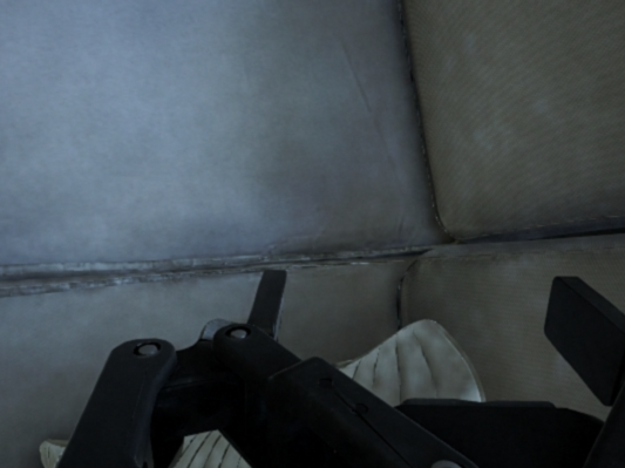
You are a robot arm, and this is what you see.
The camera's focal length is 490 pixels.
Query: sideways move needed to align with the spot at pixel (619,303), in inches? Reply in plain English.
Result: Measured left/right from the fingertips, the spot at pixel (619,303) sits 5.6 in right.
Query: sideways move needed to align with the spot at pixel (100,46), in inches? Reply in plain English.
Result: Measured left/right from the fingertips, the spot at pixel (100,46) sits 7.2 in left.
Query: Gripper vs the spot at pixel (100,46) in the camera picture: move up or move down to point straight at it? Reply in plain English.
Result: In this camera frame, the fingers aim at the spot at pixel (100,46) once they move up.
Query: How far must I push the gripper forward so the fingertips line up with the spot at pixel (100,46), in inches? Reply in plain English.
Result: Looking down the gripper's axis, the fingertips are behind the spot at pixel (100,46) by 8.3 in.
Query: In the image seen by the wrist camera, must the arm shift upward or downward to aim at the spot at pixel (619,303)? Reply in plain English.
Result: In image space, the end effector points at the spot at pixel (619,303) after moving down.
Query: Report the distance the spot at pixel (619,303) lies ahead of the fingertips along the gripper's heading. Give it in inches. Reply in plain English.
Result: Moving straight along its axis, the tool tip reaches the level of the spot at pixel (619,303) after 3.9 in.
